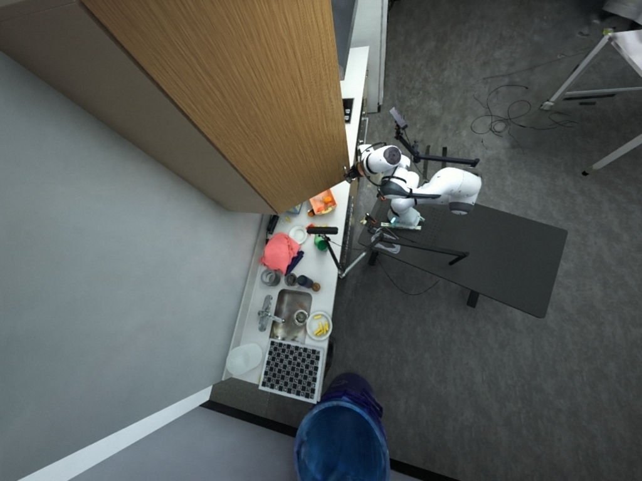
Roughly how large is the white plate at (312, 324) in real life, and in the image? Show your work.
Real size ≈ 17.6 cm
Edges: (306, 325), (332, 325)
Size in the image = 332 − 306 = 26 px
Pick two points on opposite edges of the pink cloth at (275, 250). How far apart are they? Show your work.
Real size ≈ 23.3 cm
Edges: (266, 244), (291, 261)
Size in the image = √((291 − 266)² + (261 − 244)²) = 30 px
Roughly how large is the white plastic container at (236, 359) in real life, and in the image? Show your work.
Real size ≈ 24.1 cm
Edges: (226, 366), (261, 349)
Size in the image = √((261 − 226)² + (366 − 349)²) = 39 px
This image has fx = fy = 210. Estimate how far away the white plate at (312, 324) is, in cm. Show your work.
Distance from the camera = focal length × real size / size in the image = 210 × 17.6 / 26 = 142.2 cm
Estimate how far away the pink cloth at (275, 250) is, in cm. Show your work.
Distance from the camera = focal length × real size / size in the image = 210 × 23.3 / 30 = 163.1 cm
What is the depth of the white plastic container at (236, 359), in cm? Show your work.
Distance from the camera = focal length × real size / size in the image = 210 × 24.1 / 39 = 129.8 cm
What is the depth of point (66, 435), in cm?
66.7
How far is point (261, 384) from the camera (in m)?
1.40
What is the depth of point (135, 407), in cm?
86.8
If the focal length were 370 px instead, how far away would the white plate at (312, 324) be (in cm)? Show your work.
Distance from the camera = focal length × real size / size in the image = 370 × 17.6 / 26 = 250.5 cm
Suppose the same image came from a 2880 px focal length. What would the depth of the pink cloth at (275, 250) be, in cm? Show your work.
Distance from the camera = focal length × real size / size in the image = 2880 × 23.3 / 30 = 2236.8 cm
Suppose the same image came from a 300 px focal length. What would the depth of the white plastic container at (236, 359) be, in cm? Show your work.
Distance from the camera = focal length × real size / size in the image = 300 × 24.1 / 39 = 185.4 cm
